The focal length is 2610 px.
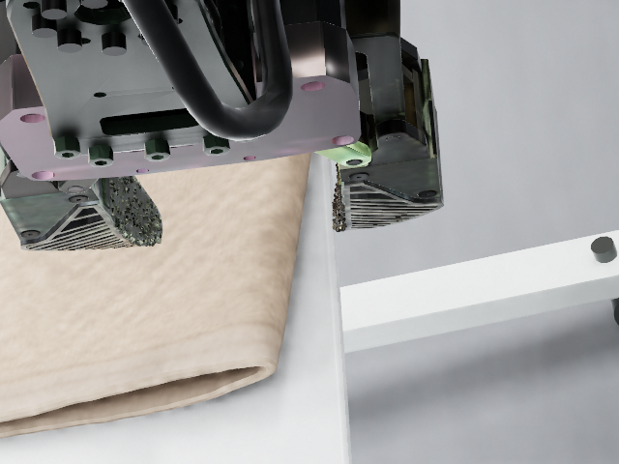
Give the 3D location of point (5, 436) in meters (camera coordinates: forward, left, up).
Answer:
(0.750, 0.087, -0.059)

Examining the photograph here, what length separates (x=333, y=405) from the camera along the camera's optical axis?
0.718 metres

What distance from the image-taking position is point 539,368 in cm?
178.2

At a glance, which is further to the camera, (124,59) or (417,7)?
(417,7)

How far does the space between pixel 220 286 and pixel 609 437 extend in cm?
101.2

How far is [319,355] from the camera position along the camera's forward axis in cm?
73.3

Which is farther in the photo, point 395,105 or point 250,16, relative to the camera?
point 395,105

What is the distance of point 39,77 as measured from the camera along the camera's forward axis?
1.626ft

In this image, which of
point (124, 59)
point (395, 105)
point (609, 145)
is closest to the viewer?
point (124, 59)

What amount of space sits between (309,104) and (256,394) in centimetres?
17.6

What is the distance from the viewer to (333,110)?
57.6 centimetres

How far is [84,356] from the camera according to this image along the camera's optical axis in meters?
0.748

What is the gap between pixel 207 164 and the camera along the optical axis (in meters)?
0.600

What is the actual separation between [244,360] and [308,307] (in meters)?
0.038

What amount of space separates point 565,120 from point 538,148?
0.104ft

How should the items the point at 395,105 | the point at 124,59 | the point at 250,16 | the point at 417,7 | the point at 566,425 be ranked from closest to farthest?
the point at 124,59, the point at 250,16, the point at 395,105, the point at 566,425, the point at 417,7

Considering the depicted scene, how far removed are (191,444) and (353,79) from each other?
18.8cm

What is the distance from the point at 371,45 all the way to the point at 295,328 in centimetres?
17.2

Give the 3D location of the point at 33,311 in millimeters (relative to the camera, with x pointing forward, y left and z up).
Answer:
(772, 82, -24)

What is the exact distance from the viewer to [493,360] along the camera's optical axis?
1.802 metres

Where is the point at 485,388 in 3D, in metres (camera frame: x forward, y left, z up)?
(1.787, -0.120, -0.107)

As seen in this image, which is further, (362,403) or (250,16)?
(362,403)

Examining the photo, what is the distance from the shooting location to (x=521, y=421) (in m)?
1.755
